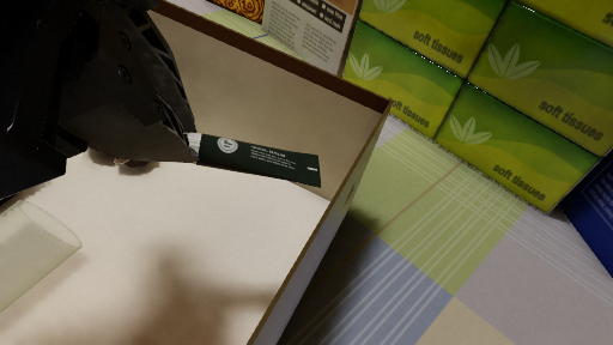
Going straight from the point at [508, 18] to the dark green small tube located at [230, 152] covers 28 cm.
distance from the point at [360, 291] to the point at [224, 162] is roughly 17 cm
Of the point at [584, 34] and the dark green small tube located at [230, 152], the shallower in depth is the dark green small tube located at [230, 152].
